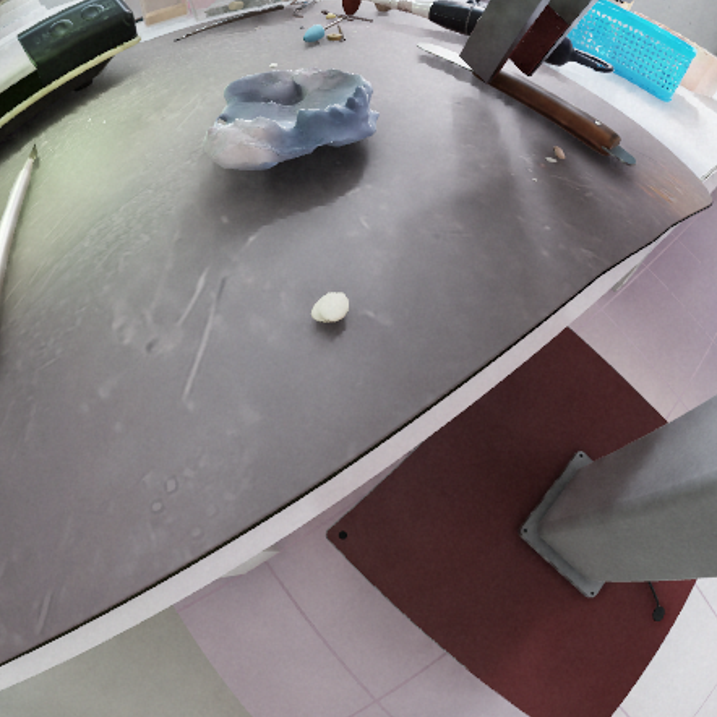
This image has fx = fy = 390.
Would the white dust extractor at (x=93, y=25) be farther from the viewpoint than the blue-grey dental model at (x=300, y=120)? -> Yes
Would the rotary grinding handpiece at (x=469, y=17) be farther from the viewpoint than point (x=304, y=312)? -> Yes
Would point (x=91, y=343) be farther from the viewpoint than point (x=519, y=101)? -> No
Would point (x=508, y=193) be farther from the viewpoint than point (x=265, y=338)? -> Yes
